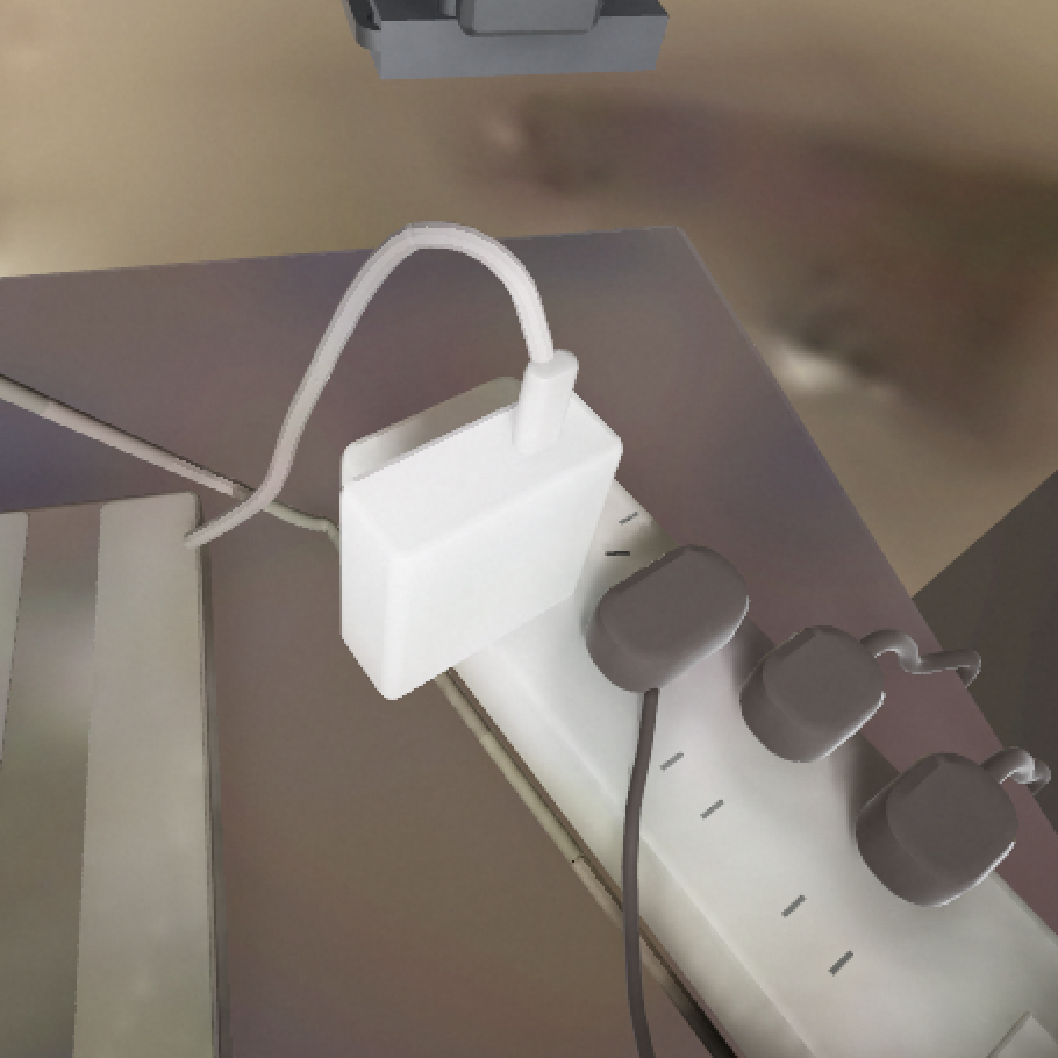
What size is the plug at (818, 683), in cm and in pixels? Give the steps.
Real size ≈ 3.1 cm
Edges: (760, 742), (860, 643)
Size in the image = √((860 − 760)² + (742 − 643)²) = 141 px
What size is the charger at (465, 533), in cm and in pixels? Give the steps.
Real size ≈ 6.8 cm
Edges: (342, 614), (617, 435)
Size in the image = √((617 − 342)² + (614 − 435)²) = 328 px
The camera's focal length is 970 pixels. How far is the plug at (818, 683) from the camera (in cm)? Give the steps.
Depth = focal length × real size ÷ size in the image = 970 × 3.1 ÷ 141 = 21.3 cm
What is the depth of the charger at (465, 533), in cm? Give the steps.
Depth = focal length × real size ÷ size in the image = 970 × 6.8 ÷ 328 = 20.1 cm
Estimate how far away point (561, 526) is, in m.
0.20
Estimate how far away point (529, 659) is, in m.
0.22
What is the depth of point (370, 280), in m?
0.16
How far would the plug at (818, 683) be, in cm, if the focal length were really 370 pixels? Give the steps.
Depth = focal length × real size ÷ size in the image = 370 × 3.1 ÷ 141 = 8.1 cm
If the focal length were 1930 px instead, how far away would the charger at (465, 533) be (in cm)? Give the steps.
Depth = focal length × real size ÷ size in the image = 1930 × 6.8 ÷ 328 = 40.0 cm
